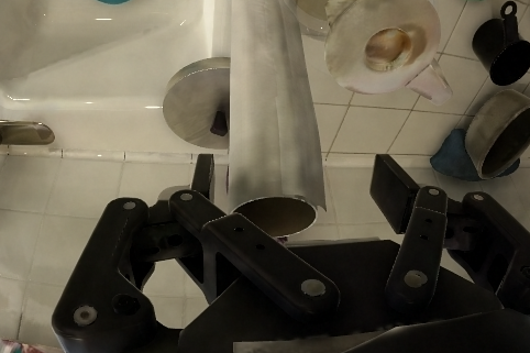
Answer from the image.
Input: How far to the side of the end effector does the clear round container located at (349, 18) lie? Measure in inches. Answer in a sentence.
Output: In the left-right direction, the clear round container located at (349, 18) is displaced from the claw by 2.1 inches right.
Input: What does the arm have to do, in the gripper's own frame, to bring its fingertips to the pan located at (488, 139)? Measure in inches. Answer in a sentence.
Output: Move the gripper 14.2 inches right, 3.4 inches down and 9.9 inches forward.
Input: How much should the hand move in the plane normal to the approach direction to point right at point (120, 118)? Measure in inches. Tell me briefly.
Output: Shift 7.6 inches left and 3.3 inches down.
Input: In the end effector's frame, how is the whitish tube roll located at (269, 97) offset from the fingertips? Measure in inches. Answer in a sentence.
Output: It's 0.4 inches left, 1.0 inches up and 1.2 inches forward in the gripper's frame.
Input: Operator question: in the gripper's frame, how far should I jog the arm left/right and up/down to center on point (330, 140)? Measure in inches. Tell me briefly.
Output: You'd move 5.1 inches right and 5.2 inches down.
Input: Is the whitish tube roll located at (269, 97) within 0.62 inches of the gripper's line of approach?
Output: no
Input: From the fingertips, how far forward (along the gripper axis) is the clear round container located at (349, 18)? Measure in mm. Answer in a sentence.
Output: Depth-wise, along the approach, the clear round container located at (349, 18) lies in front of the fingers by 93 millimeters.
